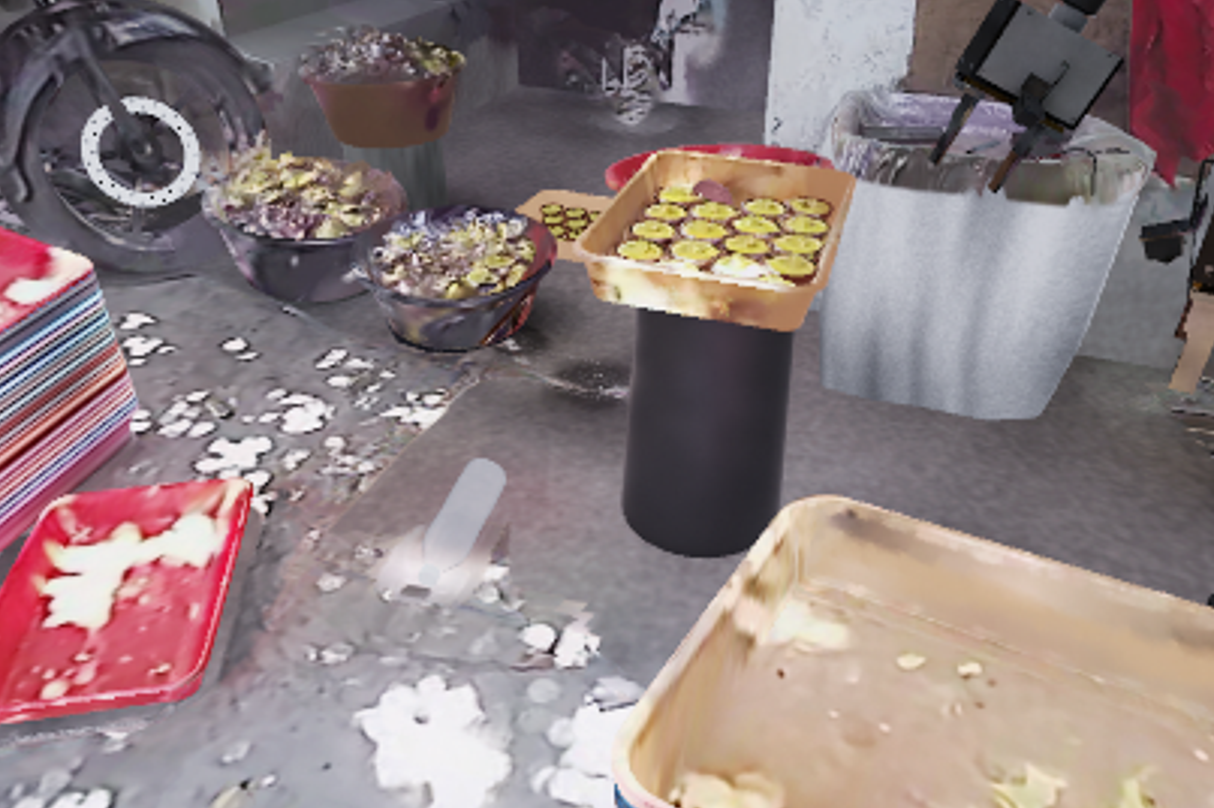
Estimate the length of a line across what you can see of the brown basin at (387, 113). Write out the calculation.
Physical size ≈ 34.2 cm
Edge pixels: (320, 108), (454, 97)
Size in the image = √((454 − 320)² + (108 − 97)²) = 134 px
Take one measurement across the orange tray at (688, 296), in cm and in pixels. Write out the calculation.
Physical size ≈ 32.1 cm
Edge pixels: (600, 215), (836, 254)
Size in the image = √((836 − 600)² + (254 − 215)²) = 239 px
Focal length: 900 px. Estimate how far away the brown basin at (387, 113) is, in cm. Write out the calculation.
Distance = focal length × physical size ÷ size in the image = 900 × 34.2 ÷ 134 = 229.7 cm
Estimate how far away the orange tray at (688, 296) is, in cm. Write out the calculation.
Distance = focal length × physical size ÷ size in the image = 900 × 32.1 ÷ 239 = 120.9 cm
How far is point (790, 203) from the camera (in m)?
1.384
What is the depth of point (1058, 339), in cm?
161.7
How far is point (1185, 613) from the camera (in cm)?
61.2
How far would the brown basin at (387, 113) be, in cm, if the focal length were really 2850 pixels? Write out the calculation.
Distance = focal length × physical size ÷ size in the image = 2850 × 34.2 ÷ 134 = 727.4 cm
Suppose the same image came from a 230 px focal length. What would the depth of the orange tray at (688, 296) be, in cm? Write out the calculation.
Distance = focal length × physical size ÷ size in the image = 230 × 32.1 ÷ 239 = 30.9 cm
